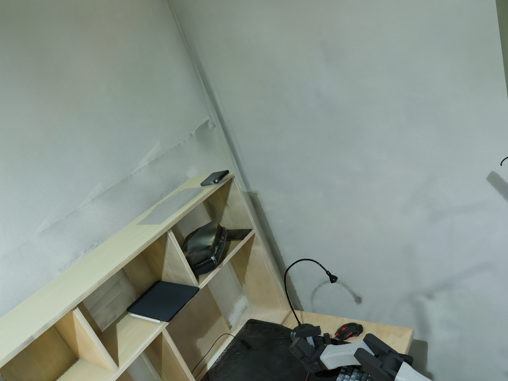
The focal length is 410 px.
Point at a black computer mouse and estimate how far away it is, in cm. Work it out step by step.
Position in the image: (354, 327)
Edges: (335, 335), (362, 326)
Span in the image = √((362 − 335)² + (335 − 326)²) = 28 px
Physical span ≈ 12.0 cm
Depth = focal length × physical span / span in the image = 410 × 12.0 / 28 = 175.7 cm
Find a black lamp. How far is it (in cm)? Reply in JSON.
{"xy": [293, 334], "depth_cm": 178.9}
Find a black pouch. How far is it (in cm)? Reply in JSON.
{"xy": [205, 256], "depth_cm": 152.9}
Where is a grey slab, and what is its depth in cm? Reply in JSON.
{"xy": [158, 216], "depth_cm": 153.2}
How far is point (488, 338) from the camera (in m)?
1.859
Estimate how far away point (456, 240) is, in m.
1.700
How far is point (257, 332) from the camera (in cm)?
189.4
